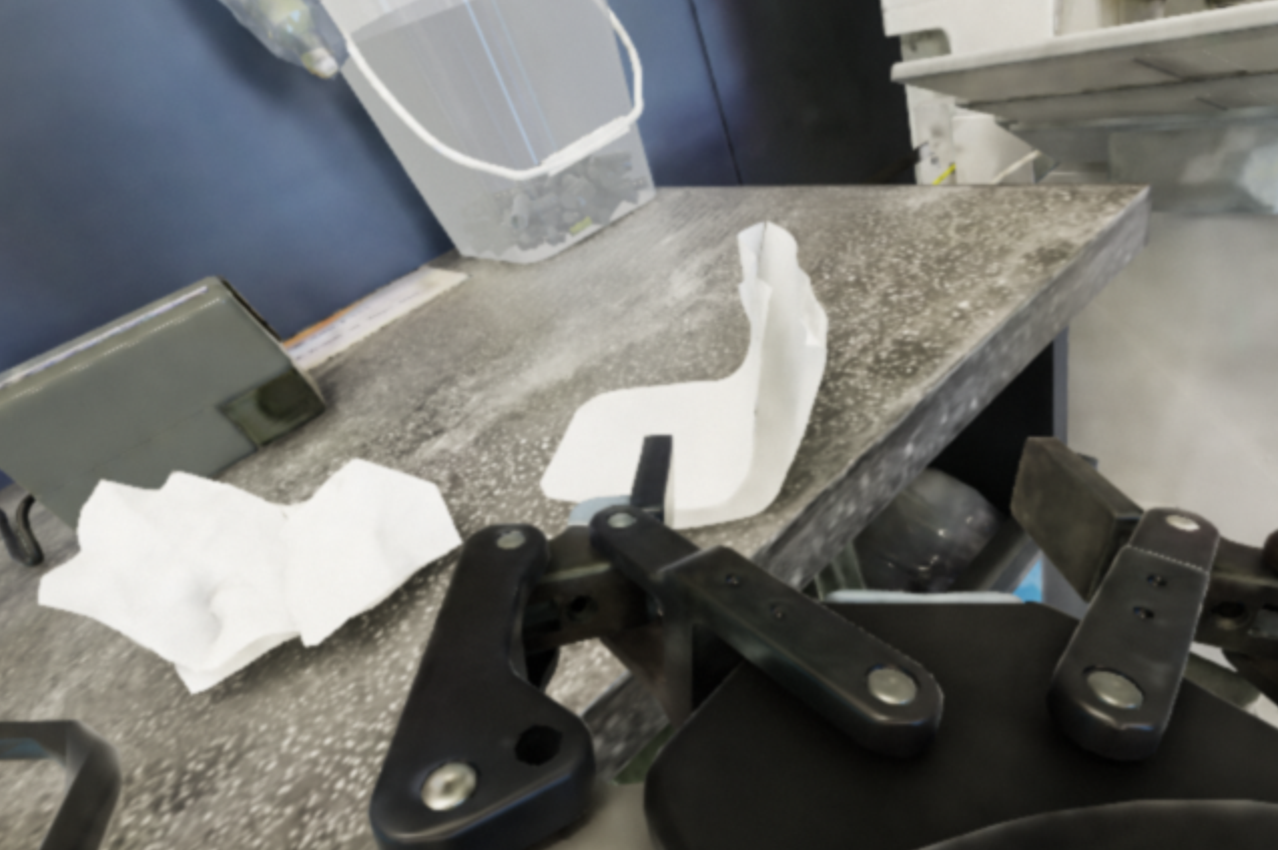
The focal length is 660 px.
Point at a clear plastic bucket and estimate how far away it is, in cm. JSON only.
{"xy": [528, 17], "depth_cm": 48.8}
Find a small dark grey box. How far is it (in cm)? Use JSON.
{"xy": [107, 409], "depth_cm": 38.7}
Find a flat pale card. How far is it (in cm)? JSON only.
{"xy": [338, 335], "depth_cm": 59.3}
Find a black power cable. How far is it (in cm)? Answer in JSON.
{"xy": [15, 554], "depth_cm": 41.6}
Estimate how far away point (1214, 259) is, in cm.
62.9
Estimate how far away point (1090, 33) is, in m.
0.331
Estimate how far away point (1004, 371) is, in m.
0.296
